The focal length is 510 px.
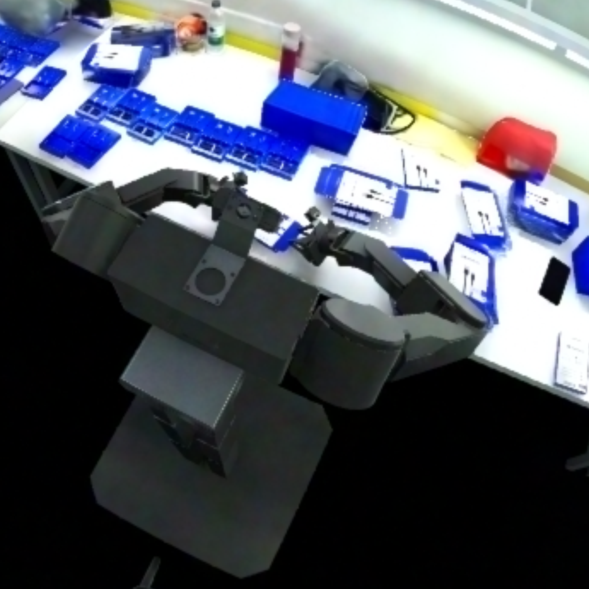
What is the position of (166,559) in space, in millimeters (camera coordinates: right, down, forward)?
(-433, 915, 1542)

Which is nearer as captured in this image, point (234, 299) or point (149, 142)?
point (234, 299)

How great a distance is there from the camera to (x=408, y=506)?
170.9 centimetres

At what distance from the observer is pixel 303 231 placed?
1249 millimetres

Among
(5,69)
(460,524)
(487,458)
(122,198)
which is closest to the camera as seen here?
(122,198)

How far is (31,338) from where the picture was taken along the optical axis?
1822mm

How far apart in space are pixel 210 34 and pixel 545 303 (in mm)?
1330

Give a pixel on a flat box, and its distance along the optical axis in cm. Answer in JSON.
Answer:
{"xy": [381, 193], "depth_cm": 132.0}

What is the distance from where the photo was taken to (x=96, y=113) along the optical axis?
1392 millimetres

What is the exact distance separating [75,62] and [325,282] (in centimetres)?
116.5

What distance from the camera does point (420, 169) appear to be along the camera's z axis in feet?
4.618

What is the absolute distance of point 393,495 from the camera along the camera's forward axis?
1.722 metres

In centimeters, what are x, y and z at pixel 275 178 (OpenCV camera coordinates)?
(-5.2, -31.8, 136.1)

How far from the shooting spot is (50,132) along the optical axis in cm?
133.8

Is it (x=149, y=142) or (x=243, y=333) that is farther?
(x=149, y=142)

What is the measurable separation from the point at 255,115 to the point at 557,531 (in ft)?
6.293

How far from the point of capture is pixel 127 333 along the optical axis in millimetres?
1886

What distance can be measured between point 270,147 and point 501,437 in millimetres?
1412
